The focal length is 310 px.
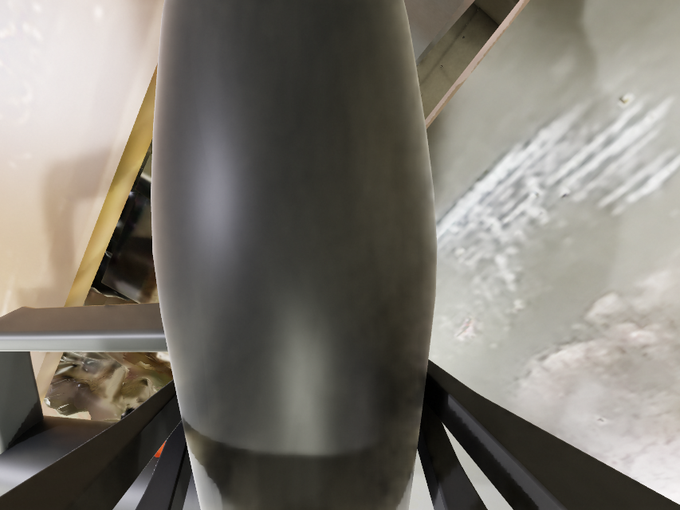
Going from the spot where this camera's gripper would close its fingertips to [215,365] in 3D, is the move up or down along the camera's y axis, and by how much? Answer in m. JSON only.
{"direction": "up", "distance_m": 0.021}

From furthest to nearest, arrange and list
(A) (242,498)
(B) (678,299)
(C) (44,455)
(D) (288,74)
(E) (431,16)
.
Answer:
(E) (431,16), (B) (678,299), (C) (44,455), (A) (242,498), (D) (288,74)

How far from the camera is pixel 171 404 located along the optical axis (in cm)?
8.1

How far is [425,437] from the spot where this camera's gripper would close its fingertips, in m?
0.043

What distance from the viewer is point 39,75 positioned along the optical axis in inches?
5.24

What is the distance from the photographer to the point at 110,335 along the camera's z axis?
9.0 centimetres

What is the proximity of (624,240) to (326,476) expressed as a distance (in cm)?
15.5

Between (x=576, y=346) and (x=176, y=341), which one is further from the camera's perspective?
(x=576, y=346)

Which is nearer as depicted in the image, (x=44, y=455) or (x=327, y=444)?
(x=327, y=444)

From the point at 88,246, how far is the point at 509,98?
0.708 feet

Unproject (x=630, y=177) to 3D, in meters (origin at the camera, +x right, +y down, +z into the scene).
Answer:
(0.115, -0.031, 0.132)

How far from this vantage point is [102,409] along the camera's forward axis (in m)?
0.783

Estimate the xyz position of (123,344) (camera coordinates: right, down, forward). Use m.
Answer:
(-0.065, 0.027, 0.090)

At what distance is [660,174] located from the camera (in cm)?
13.1

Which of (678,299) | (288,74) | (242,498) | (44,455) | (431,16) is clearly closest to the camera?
(288,74)

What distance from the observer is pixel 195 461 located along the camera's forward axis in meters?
0.073

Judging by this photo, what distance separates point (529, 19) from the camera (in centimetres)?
11.3

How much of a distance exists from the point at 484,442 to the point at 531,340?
0.392 feet

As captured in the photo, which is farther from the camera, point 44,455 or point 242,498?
point 44,455

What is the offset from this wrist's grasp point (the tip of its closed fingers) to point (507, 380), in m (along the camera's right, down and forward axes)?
(0.102, 0.027, 0.064)

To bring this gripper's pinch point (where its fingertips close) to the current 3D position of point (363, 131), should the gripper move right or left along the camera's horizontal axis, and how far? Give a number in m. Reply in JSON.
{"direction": "right", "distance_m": 0.016}

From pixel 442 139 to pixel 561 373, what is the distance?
0.449 ft

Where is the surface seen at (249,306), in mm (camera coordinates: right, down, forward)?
(-15, 8, 49)

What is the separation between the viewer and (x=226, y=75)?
0.043 metres

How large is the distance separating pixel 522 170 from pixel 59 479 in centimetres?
16.5

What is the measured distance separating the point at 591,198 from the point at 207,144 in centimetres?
15.2

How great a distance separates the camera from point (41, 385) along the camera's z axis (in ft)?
0.726
